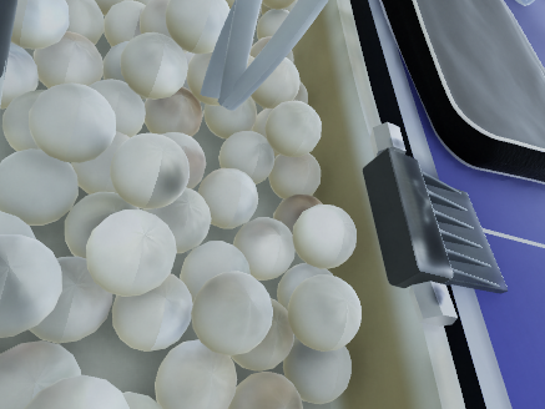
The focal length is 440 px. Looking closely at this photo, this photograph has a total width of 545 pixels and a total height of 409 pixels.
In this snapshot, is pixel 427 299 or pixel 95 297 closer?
pixel 95 297

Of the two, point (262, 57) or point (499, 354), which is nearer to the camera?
point (262, 57)

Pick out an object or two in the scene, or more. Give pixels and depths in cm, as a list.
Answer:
- white ball (183, 382): 20.3 cm
- dark grey clip (440, 221): 26.7 cm
- grey case (491, 56): 37.8 cm

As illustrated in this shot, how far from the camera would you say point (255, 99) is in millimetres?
314

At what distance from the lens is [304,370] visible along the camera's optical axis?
23.9 centimetres

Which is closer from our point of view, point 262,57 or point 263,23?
point 262,57

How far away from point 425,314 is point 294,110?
0.481 ft

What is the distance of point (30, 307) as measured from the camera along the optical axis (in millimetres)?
164

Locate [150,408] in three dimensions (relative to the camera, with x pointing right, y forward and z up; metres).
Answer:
(-0.052, 0.193, -0.086)

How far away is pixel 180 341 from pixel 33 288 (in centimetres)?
10.1

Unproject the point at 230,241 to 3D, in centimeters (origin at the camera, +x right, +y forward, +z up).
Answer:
(-2.8, 29.3, -2.4)

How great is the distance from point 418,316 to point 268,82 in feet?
0.580

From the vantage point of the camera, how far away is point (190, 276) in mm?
236

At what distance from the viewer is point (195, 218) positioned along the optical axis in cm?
24.3

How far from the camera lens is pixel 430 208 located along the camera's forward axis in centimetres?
25.2

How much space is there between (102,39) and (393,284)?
0.264 metres

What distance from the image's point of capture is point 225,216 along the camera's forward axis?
268 mm

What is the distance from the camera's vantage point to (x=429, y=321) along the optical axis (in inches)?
8.87
